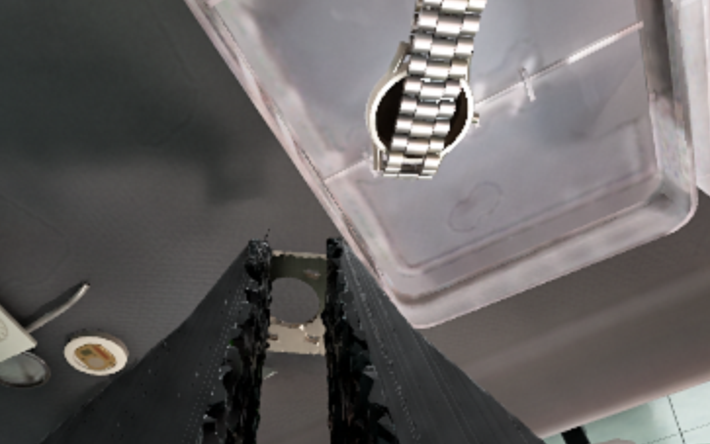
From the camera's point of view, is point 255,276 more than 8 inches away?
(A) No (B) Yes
A
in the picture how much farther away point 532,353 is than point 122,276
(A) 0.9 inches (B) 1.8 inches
B
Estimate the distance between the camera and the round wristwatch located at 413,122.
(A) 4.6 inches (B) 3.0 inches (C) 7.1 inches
A
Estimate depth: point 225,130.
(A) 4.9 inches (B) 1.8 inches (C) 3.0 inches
A
